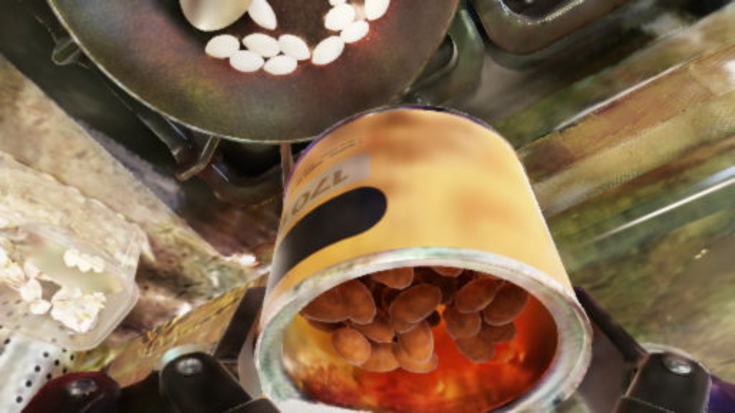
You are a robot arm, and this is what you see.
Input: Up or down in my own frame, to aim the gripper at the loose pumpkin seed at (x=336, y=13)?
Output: up
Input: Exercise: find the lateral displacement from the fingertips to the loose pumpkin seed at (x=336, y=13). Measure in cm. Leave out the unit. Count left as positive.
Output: 3.0
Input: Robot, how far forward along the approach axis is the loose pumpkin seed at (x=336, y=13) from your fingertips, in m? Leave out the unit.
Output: 0.150
